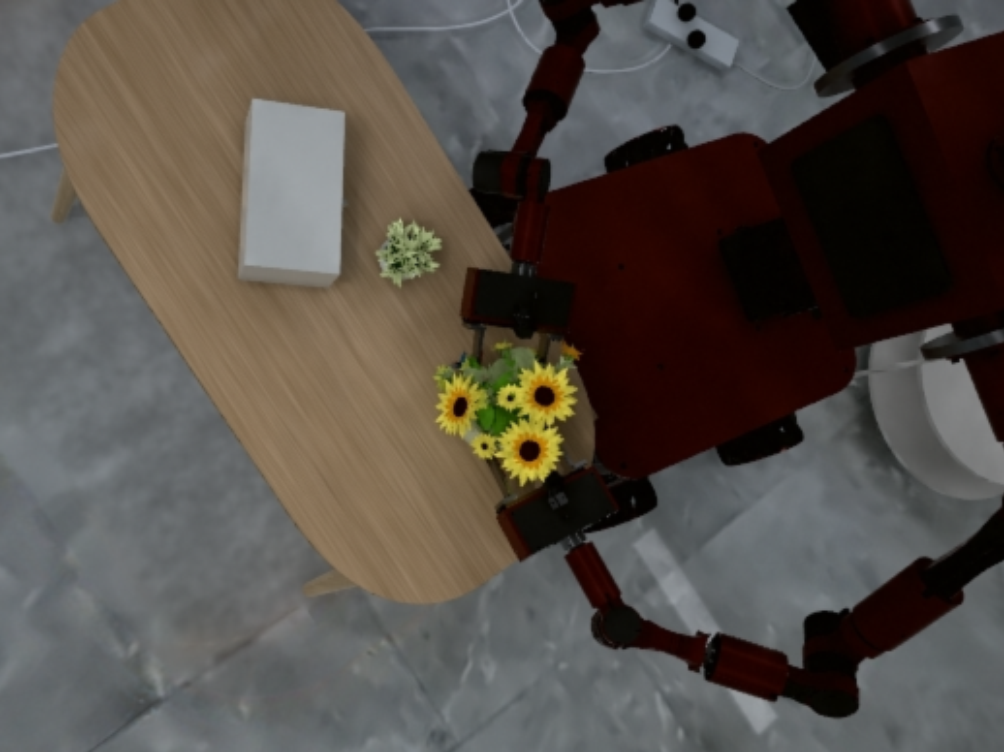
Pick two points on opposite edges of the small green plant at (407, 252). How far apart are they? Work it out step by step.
Actual size ≈ 8.3 cm
Edges: (386, 241), (433, 267)
Apparent size = √((433 - 386)² + (267 - 241)²) = 54 px
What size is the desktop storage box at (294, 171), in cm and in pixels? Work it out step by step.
Actual size ≈ 25.8 cm
Edges: (289, 284), (298, 104)
Apparent size = √((298 - 289)² + (284 - 104)²) = 180 px
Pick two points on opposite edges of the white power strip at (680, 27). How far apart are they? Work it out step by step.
Actual size ≈ 23.6 cm
Edges: (649, 10), (734, 57)
Apparent size = √((734 - 649)² + (57 - 10)²) = 97 px
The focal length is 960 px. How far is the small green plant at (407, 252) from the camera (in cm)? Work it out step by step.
Depth = focal length × actual size / apparent size = 960 × 8.3 / 54 = 147.6 cm
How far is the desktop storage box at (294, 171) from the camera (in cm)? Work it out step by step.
Depth = focal length × actual size / apparent size = 960 × 25.8 / 180 = 137.6 cm
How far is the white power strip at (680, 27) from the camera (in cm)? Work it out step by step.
Depth = focal length × actual size / apparent size = 960 × 23.6 / 97 = 233.6 cm
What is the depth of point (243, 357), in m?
1.399
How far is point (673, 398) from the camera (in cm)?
174.6
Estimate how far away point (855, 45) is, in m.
1.202
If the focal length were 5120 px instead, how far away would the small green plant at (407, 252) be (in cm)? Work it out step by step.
Depth = focal length × actual size / apparent size = 5120 × 8.3 / 54 = 787.0 cm
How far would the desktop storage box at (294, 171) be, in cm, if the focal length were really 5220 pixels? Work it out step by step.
Depth = focal length × actual size / apparent size = 5220 × 25.8 / 180 = 748.2 cm
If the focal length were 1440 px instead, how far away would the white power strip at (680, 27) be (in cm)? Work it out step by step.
Depth = focal length × actual size / apparent size = 1440 × 23.6 / 97 = 350.4 cm
